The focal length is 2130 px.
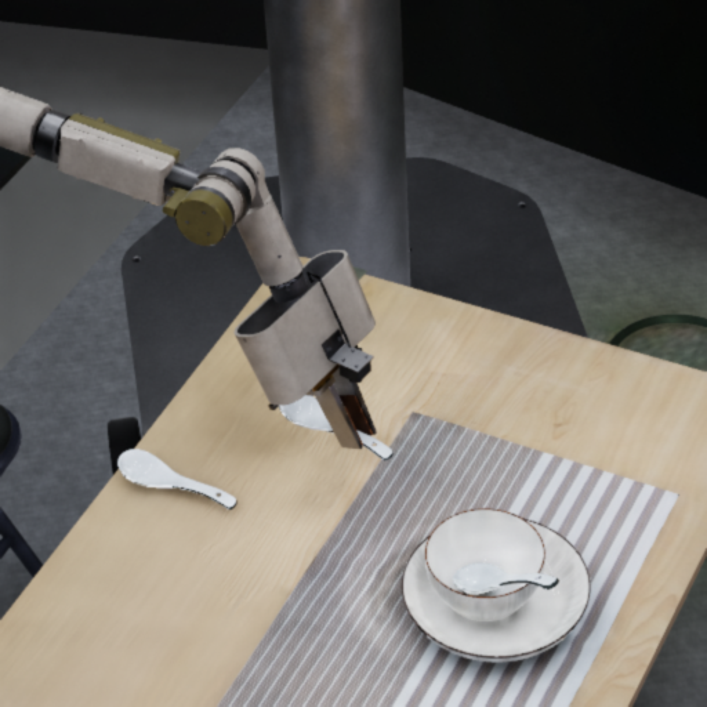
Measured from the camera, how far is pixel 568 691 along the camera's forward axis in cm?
199.2

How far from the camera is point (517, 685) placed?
2000 millimetres

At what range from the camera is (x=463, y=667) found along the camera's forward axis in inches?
79.47

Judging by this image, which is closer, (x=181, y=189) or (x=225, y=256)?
(x=181, y=189)

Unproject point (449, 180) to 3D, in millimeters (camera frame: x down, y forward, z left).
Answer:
(-241, 2961, -134)

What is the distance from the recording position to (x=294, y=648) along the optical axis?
204.6cm

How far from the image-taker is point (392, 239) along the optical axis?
2.615 metres

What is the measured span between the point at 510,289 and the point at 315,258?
2.338 ft

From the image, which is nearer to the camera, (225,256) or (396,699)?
(396,699)

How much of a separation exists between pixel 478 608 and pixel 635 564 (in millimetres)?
198

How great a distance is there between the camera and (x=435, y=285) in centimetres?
279.8

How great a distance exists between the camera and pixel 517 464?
221.3 centimetres

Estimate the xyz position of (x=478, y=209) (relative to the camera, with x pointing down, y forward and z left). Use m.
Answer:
(-0.198, 2.911, -0.171)

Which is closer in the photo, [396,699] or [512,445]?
[396,699]

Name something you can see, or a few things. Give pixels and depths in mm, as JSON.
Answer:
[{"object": "white soup spoon", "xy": [145, 475], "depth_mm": 2225}]

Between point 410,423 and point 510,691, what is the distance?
1.226 ft

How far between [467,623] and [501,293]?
80.9 cm

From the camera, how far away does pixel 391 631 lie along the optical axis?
2.055 meters
